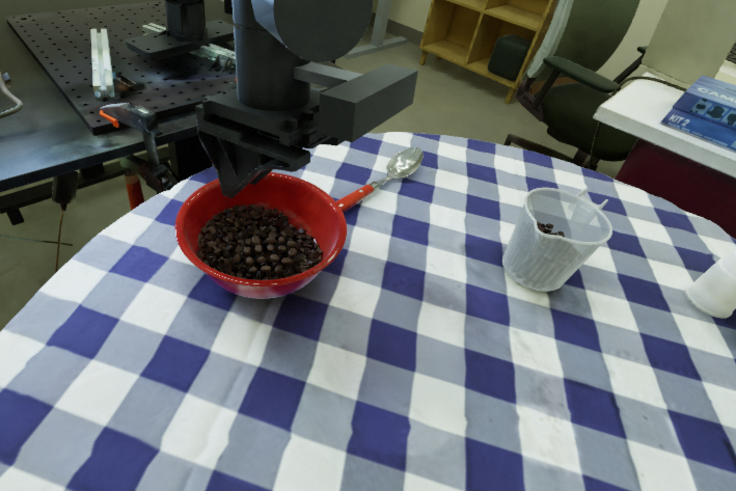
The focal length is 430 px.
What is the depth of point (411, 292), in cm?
44.4
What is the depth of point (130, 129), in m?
0.584
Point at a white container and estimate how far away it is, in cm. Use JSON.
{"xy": [731, 279], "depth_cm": 44.0}
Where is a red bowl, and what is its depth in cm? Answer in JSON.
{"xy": [321, 220], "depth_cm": 46.8}
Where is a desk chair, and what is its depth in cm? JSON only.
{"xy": [605, 18], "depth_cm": 166.3}
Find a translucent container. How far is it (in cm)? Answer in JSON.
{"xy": [567, 215], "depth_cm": 47.2}
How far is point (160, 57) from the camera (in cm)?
69.7
